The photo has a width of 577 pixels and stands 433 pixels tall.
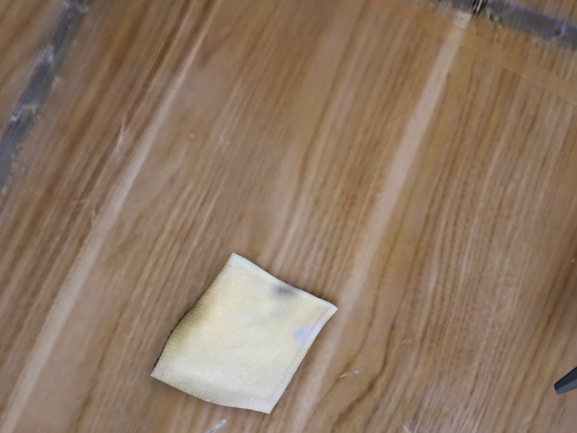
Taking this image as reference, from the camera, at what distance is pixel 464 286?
3.190 feet

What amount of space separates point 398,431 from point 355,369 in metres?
0.050

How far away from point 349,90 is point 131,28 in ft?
0.542

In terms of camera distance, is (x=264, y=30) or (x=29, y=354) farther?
(x=264, y=30)

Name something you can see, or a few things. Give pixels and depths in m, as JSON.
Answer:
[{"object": "yellow cloth", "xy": [247, 325], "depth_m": 0.943}]

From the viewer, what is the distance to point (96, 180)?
0.994m

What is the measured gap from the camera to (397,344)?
956 millimetres

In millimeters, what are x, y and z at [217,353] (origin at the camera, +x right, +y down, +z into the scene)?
(-46, 89, 932)

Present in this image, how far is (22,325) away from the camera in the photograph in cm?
95.5

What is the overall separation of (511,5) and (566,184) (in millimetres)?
146

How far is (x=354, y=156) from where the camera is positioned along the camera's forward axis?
39.57 inches

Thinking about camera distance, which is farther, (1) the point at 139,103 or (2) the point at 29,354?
(1) the point at 139,103

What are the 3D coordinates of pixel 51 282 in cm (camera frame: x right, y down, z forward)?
(-16.0, 4.5, 96.6)

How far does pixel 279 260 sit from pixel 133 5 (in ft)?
0.734

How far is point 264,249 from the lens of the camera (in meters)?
0.979

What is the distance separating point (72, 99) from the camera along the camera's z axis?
3.334 ft

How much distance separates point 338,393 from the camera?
94.3 cm
